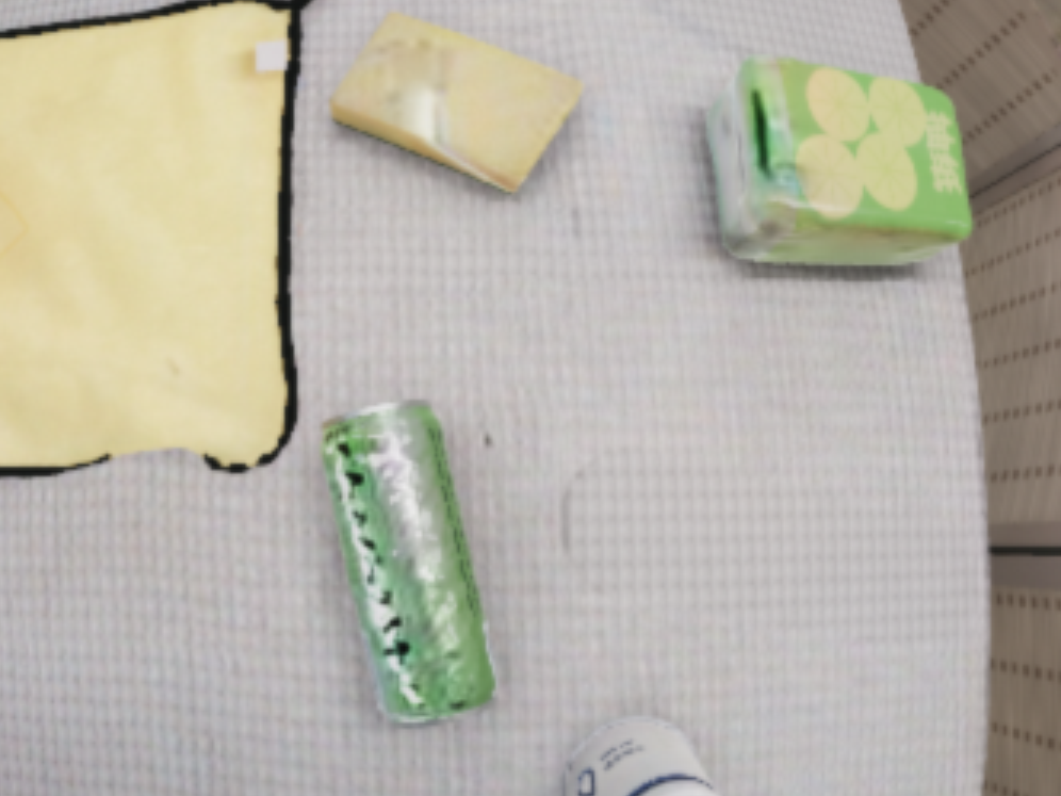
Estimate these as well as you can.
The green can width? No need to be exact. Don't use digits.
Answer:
Five centimetres
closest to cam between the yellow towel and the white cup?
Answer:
The white cup
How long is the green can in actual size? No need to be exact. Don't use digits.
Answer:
Fourteen centimetres
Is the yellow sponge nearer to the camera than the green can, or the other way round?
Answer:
The green can
